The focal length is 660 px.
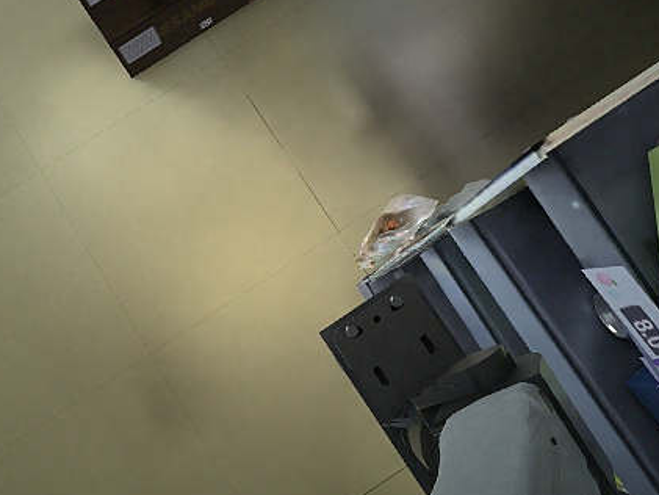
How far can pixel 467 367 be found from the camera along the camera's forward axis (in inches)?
14.33

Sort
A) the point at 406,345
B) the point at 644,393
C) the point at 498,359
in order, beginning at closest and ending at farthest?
the point at 498,359
the point at 406,345
the point at 644,393

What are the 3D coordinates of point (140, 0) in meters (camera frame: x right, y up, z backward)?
(-0.483, 0.629, -1.647)

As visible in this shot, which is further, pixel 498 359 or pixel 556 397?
pixel 498 359

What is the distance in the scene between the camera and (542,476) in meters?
0.248

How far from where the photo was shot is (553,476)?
259 mm

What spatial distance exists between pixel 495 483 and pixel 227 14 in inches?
72.24

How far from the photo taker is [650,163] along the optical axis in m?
0.506

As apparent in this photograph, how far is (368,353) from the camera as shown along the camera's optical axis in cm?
47.6

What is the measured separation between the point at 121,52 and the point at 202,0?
256 mm

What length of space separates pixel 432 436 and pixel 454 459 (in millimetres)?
119

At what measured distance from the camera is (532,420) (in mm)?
296

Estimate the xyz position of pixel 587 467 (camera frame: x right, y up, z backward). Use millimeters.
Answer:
(119, -102, -318)

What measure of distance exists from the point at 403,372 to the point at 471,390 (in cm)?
11.7

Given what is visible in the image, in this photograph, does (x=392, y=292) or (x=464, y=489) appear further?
(x=392, y=292)

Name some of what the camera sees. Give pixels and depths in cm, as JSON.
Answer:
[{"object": "dark brown box", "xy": [196, 7], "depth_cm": 173.9}, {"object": "snack packet", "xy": [388, 224], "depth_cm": 95.6}]

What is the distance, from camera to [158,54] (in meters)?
1.831

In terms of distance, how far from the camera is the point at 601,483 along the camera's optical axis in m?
0.326
